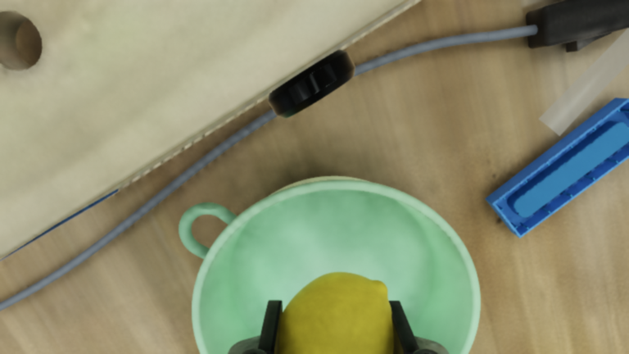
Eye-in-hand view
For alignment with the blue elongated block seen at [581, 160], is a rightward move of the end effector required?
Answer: Yes
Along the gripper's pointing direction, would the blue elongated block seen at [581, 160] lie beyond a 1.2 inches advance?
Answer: Yes
